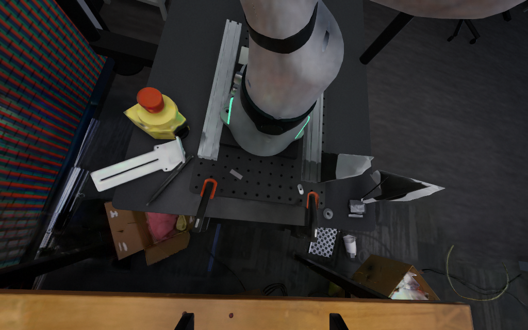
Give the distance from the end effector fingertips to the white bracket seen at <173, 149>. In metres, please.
0.356
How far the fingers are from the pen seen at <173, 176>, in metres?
0.319
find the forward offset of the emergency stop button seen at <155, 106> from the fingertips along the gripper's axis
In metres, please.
0.180
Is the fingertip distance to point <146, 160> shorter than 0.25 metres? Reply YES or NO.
NO
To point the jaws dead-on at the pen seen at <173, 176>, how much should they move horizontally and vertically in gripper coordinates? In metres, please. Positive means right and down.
[-0.183, -0.094]
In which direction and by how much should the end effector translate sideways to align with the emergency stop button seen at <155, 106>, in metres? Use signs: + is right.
-0.186
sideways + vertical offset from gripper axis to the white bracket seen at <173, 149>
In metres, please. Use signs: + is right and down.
[-0.192, -0.151]
